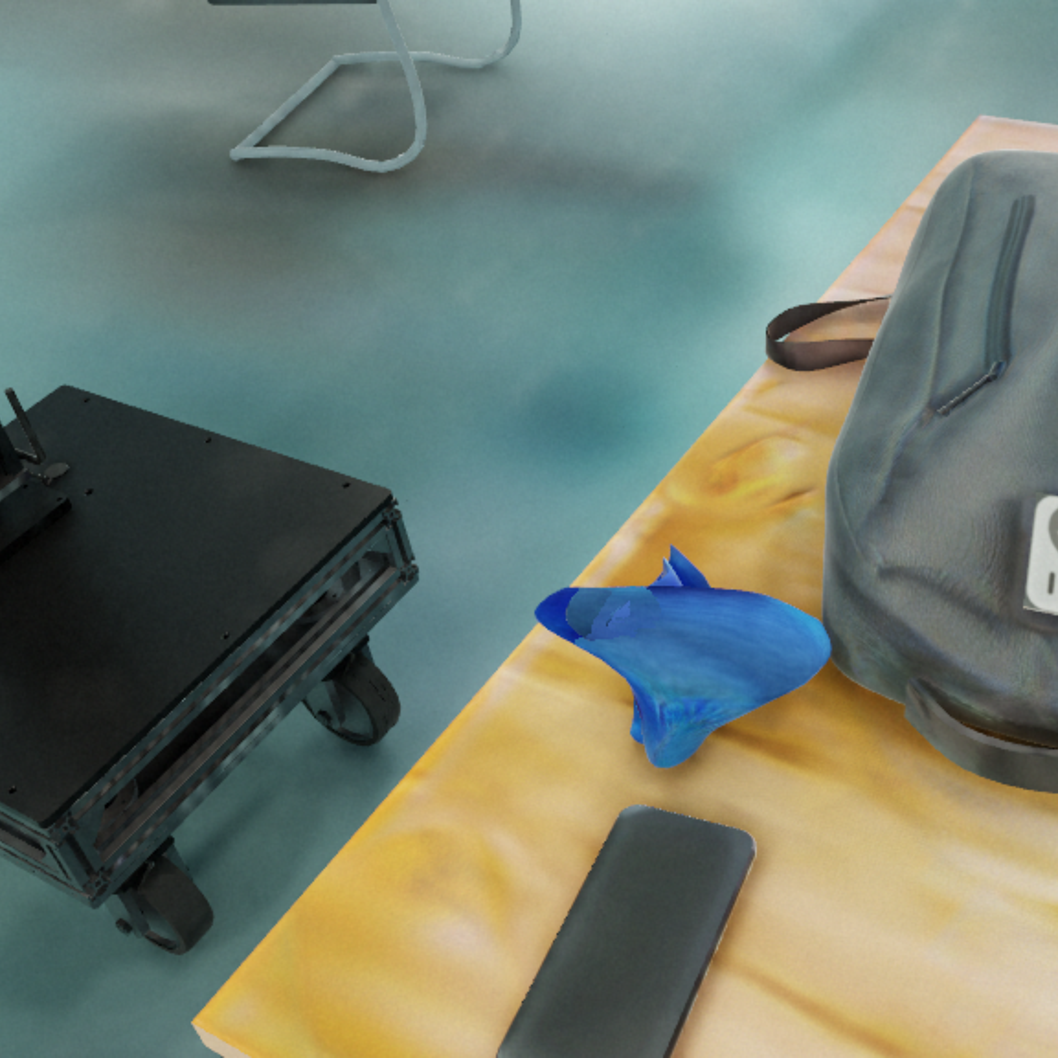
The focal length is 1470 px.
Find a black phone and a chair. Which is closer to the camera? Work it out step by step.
Black phone: pixel (607, 989), depth ≈ 68.8 cm
Chair: pixel (384, 166), depth ≈ 308.9 cm
Depths: 68.8 < 308.9
Closer: black phone
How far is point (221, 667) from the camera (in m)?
1.49
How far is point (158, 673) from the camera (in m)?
1.47
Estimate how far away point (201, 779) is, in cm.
151.4
